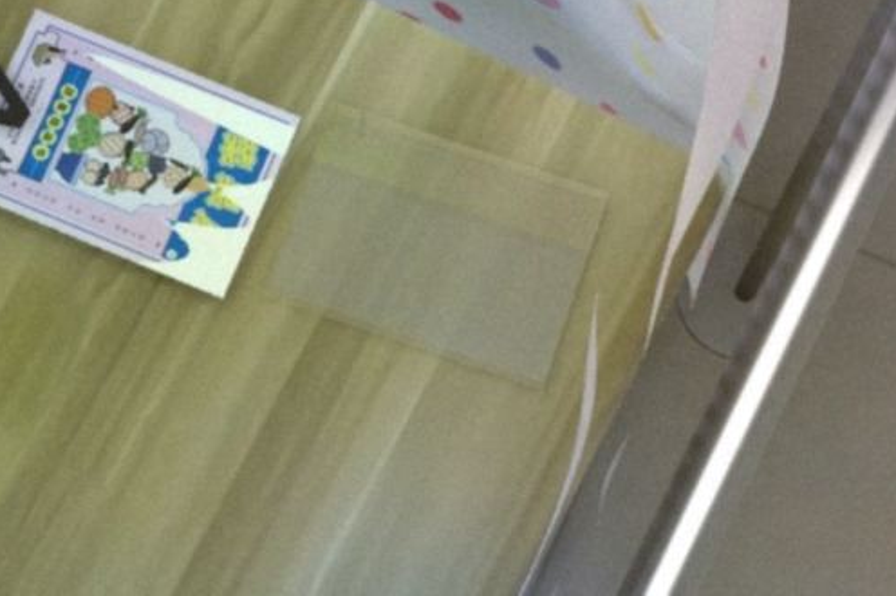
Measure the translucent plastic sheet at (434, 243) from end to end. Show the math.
Real size ≈ 21.2 cm
Edge pixels: (298, 197), (576, 291)
Size in the image = sqrt((576 - 298)^2 + (291 - 197)^2) = 293 px
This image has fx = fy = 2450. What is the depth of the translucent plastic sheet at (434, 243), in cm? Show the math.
Depth = focal length * real size / size in the image = 2450 * 21.2 / 293 = 177.3 cm
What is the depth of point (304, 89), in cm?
180.9
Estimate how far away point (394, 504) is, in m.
1.723
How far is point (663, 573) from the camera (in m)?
0.687
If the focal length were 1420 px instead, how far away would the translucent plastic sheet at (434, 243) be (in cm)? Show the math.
Depth = focal length * real size / size in the image = 1420 * 21.2 / 293 = 102.7 cm
